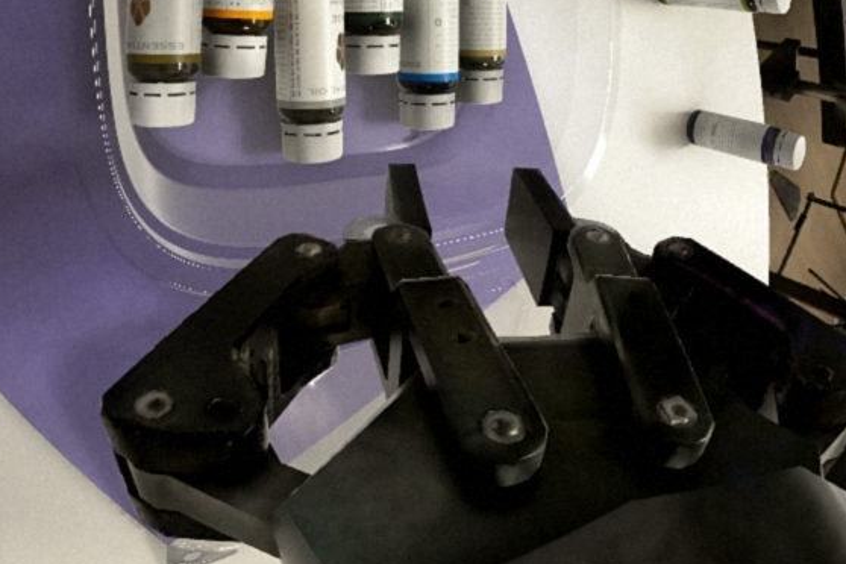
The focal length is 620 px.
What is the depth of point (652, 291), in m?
0.100
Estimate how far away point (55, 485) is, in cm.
21.8
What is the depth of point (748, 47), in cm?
37.8
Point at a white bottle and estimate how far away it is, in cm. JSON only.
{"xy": [311, 2], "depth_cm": 19.0}
